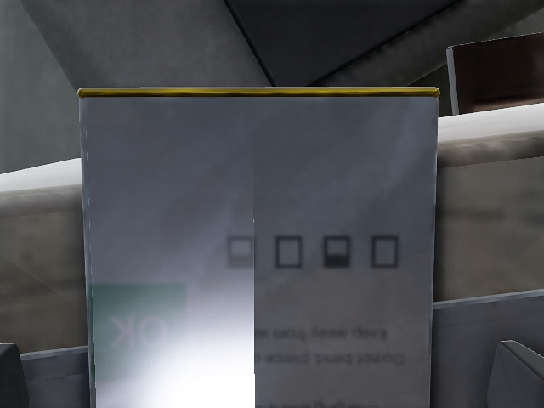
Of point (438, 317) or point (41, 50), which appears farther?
point (41, 50)

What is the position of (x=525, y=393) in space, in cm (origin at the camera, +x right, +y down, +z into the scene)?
(4.0, 2.9, 10.1)

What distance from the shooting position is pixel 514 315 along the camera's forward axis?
127mm

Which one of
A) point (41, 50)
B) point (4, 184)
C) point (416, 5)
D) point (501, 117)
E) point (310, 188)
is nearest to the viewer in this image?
point (310, 188)

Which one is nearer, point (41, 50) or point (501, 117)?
point (501, 117)

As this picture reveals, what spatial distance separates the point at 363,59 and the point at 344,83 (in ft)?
0.073

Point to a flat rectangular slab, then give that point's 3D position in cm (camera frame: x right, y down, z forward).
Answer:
[175, 200], at (-1.8, -0.1, 11.8)

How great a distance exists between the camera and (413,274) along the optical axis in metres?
0.122

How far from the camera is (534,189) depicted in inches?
4.94

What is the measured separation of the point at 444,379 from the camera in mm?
129

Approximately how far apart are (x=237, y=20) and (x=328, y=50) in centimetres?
6.9

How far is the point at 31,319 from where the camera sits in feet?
0.423

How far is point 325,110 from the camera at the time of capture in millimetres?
118

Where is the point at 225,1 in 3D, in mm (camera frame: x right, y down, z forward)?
(-33, -146, 465)

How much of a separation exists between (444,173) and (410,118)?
0.047 ft

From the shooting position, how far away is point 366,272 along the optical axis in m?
0.122

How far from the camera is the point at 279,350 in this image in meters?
0.123

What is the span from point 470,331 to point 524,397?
2.6cm
